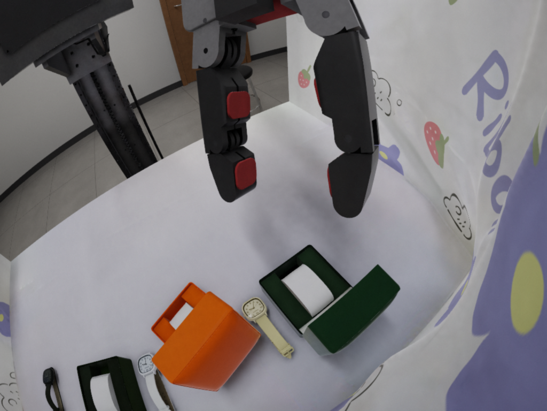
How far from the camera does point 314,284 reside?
32.9cm

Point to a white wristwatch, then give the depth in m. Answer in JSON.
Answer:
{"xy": [153, 387], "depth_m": 0.257}

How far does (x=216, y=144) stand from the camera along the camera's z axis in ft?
0.787

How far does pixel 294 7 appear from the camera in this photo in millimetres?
157

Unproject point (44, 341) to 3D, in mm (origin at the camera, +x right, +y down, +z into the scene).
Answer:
(-486, 287, 306)

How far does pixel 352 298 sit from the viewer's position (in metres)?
0.223

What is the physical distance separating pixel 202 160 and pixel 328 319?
484 mm

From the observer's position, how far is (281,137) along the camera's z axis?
24.10 inches

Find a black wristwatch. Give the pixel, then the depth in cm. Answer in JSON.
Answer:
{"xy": [49, 373], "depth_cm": 25.0}

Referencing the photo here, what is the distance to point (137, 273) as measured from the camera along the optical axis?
0.407m

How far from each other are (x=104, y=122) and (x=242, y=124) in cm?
70.6

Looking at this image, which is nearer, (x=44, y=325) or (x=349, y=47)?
(x=349, y=47)

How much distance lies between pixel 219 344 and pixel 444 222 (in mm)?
458

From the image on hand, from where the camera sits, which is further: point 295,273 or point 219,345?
point 295,273

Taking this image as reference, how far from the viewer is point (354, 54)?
0.141 meters

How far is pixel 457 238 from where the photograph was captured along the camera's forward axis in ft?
1.284

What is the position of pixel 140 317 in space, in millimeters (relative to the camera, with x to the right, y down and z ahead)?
(-228, 192, 353)

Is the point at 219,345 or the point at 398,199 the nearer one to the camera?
the point at 219,345

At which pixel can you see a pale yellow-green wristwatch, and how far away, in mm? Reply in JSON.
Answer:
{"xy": [250, 309], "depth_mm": 339}

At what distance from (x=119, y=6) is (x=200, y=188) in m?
0.434
